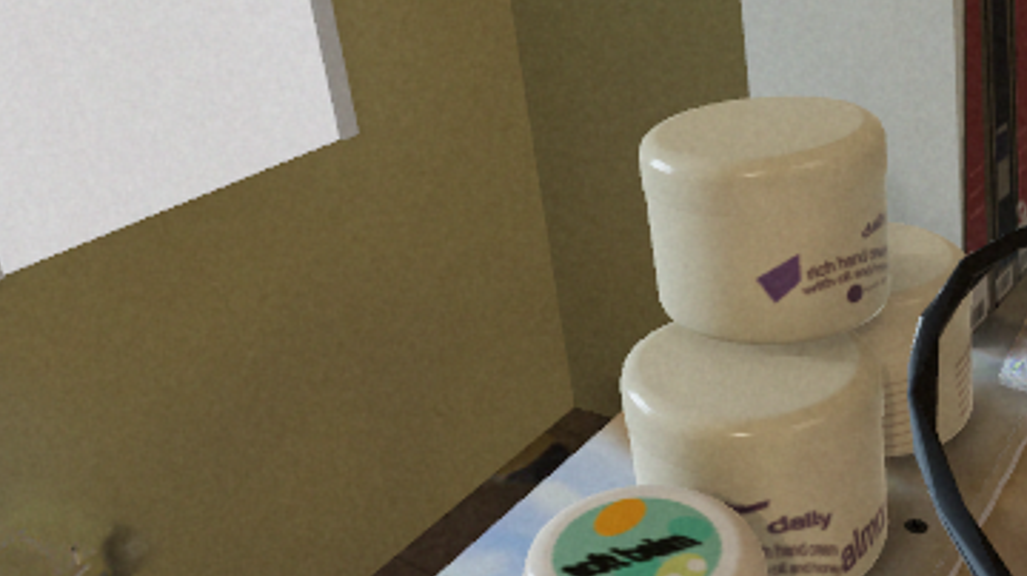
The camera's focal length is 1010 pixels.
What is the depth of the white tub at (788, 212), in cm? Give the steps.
Physical size ≈ 8.4 cm
Opposite edges: (650, 224), (886, 217)
Size in the image = √((886 - 650)² + (224 - 217)²) = 236 px
Distance from the camera = focal length · physical size / size in the image = 1010 · 8.4 / 236 = 35.9 cm
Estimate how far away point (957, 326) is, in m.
0.397
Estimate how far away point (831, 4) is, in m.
0.467
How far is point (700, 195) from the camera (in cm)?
35.3
